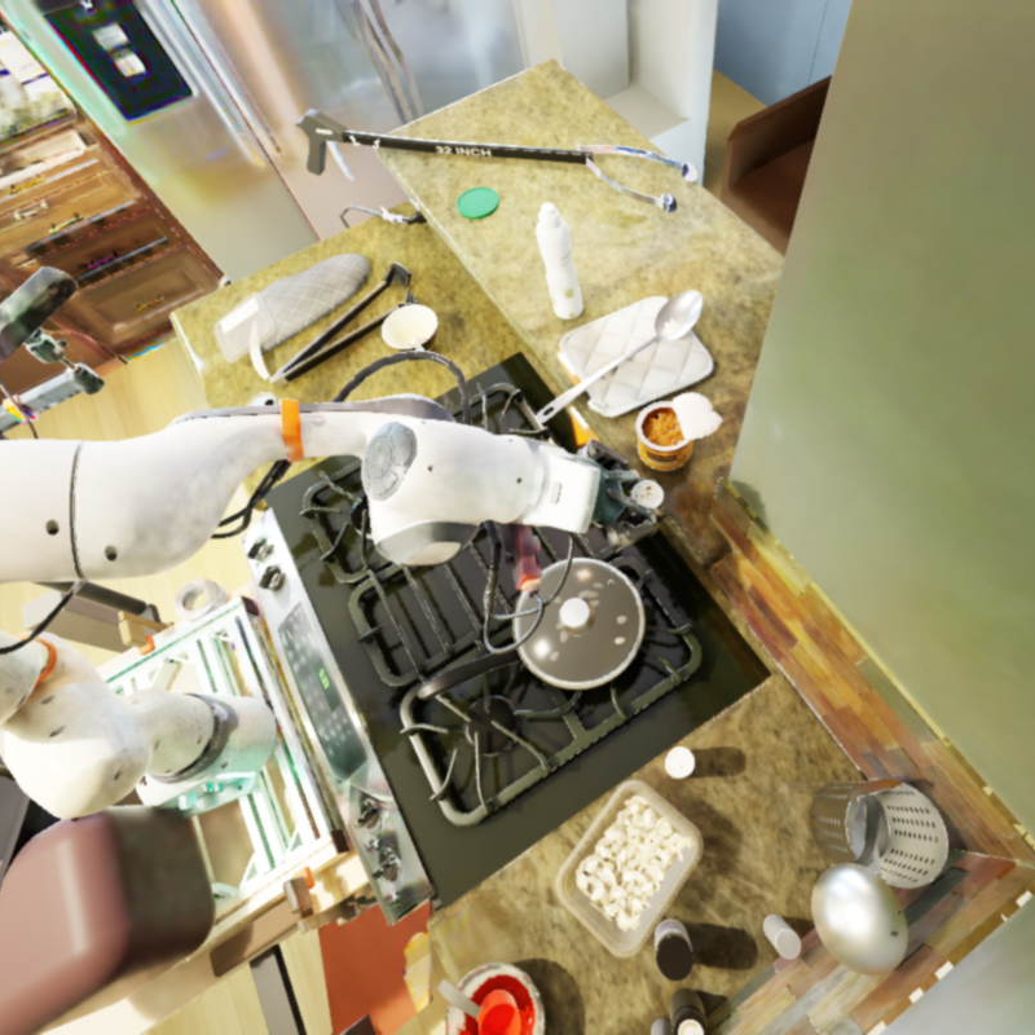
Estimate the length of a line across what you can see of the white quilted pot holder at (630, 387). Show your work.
True size ≈ 21.0 cm
Edge pixels: (591, 397), (706, 349)
Size in the image = √((706 − 591)² + (397 − 349)²) = 125 px
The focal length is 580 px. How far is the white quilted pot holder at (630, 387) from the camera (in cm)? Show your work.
Distance = focal length × true size / size in the image = 580 × 21.0 / 125 = 97.4 cm
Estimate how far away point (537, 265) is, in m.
1.094
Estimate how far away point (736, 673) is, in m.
0.924
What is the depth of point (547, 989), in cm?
77.9
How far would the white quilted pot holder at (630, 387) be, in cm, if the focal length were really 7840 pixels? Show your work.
Distance = focal length × true size / size in the image = 7840 × 21.0 / 125 = 1317.1 cm
